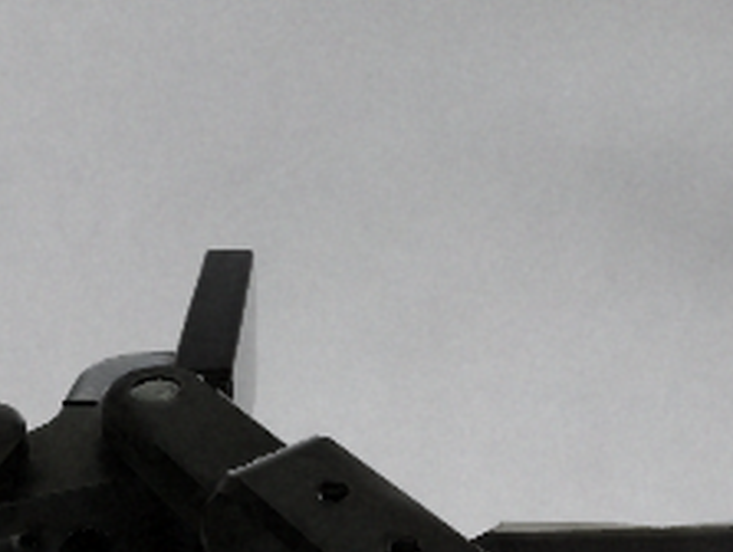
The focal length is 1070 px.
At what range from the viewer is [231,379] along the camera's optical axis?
0.404 ft

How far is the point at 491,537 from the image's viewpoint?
97mm

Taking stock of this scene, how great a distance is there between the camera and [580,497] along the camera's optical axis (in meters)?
0.309

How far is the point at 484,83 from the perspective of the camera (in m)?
0.292

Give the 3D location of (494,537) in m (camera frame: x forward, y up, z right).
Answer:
(0.097, -0.023, 0.011)

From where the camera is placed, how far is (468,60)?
0.291m

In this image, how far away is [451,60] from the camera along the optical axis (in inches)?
11.47

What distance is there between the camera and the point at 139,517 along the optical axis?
0.370 ft

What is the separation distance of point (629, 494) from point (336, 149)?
0.414ft

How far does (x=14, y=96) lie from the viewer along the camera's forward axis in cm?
30.8

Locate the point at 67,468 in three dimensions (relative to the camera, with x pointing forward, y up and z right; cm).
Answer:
(11.1, -1.9, -3.0)

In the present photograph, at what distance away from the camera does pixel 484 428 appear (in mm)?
309

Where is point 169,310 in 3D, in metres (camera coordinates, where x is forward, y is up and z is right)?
(0.313, -0.009, -0.057)

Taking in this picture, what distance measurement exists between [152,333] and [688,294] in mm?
152
